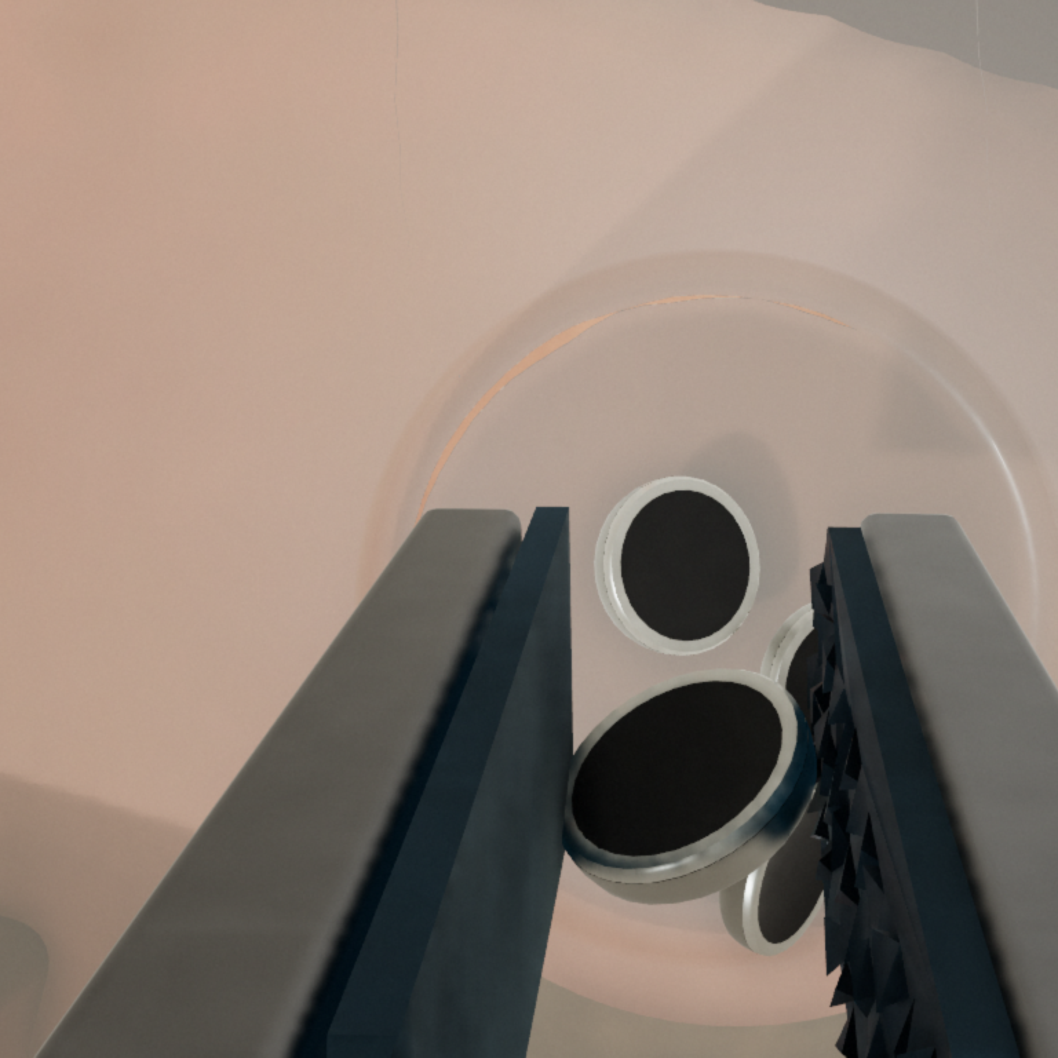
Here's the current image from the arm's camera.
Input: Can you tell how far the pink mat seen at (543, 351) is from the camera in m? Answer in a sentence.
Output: The range from the camera to the pink mat seen at (543, 351) is 0.149 meters.
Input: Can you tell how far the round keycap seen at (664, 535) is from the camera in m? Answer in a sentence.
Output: The range from the camera to the round keycap seen at (664, 535) is 0.139 meters.
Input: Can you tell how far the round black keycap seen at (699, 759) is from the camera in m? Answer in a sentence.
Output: The range from the camera to the round black keycap seen at (699, 759) is 0.092 meters.
